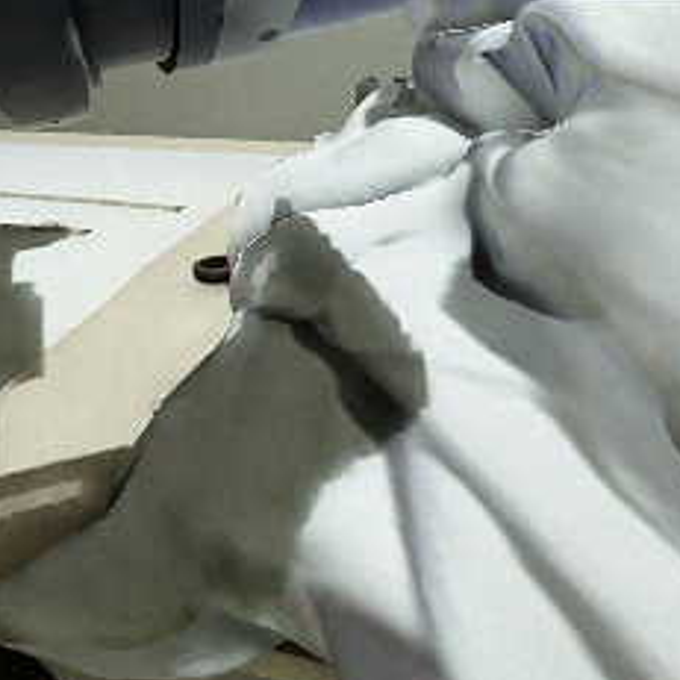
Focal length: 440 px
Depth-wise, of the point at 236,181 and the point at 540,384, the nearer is the point at 540,384.
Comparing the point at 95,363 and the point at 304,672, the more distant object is the point at 95,363.
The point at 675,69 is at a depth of 9.2 centimetres.
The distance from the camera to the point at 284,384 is 11.7 centimetres.
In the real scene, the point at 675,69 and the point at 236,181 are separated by 56.6 centimetres, point to point.
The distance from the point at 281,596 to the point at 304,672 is 4.2 centimetres.
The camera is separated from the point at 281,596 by 10.0 centimetres.
